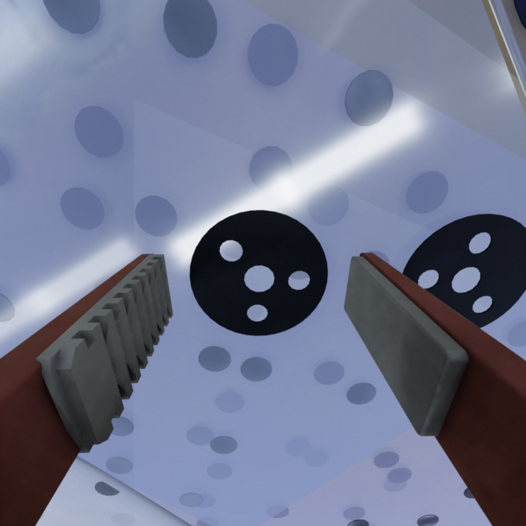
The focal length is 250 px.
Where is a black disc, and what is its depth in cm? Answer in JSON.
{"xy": [279, 290], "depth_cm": 8.8}
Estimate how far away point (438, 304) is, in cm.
4.8
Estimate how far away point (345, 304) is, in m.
0.079
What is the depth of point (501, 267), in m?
0.087
